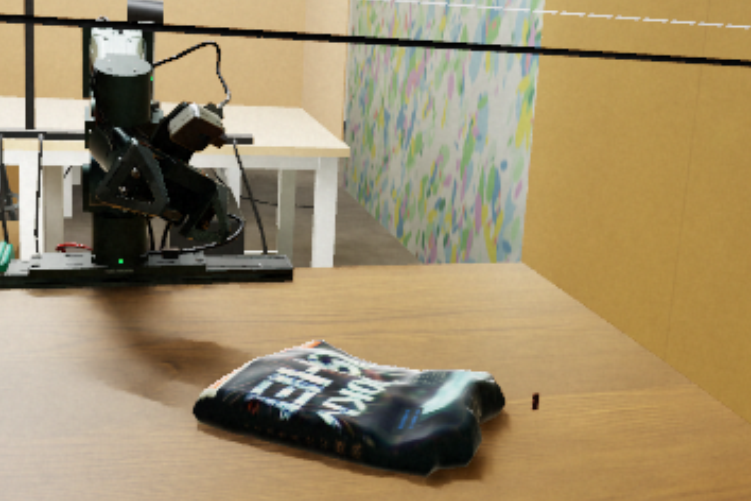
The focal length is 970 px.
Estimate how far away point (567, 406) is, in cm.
92.2
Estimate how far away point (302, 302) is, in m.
1.16
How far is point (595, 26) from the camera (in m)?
1.20
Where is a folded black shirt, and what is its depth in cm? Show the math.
Location: (412, 415)
Edges: (221, 379), (481, 430)
Size in the image = √((481 - 221)² + (430 - 379)²) = 265 px
Real size ≈ 23.0 cm
Distance from the camera = focal length × real size / size in the image = 970 × 23.0 / 265 = 84.2 cm
